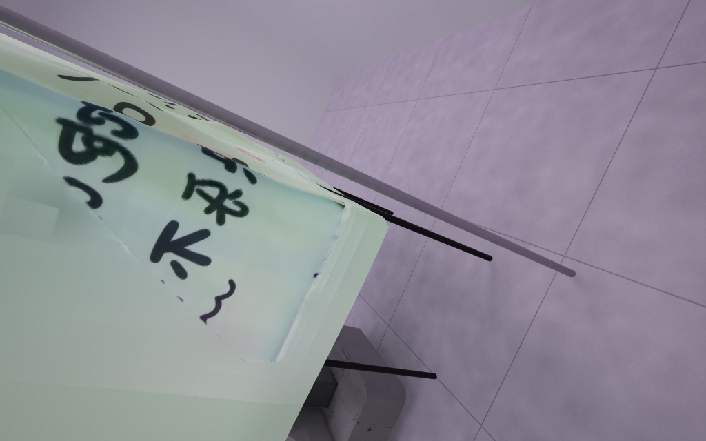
i need the depth for pixel (574,275)
Round it. Use a full sentence.
The depth of pixel (574,275) is 1.0 metres.
What depth does the camera see pixel (417,373) at? Round it. Use a full sentence.
As far as I can tell, pixel (417,373) is 1.2 metres from the camera.
Say the depth of pixel (327,431). Round it. Use a full sentence.
The distance from the camera to pixel (327,431) is 1.3 metres.
which of pixel (402,222) and pixel (350,356) does the camera see from farther away
Use a full sentence.
Between pixel (402,222) and pixel (350,356), the greater distance from the camera belongs to pixel (350,356).
the depth at pixel (365,382)? Round it. Use a full sentence.
From where the picture was taken, pixel (365,382) is about 1.2 metres away.
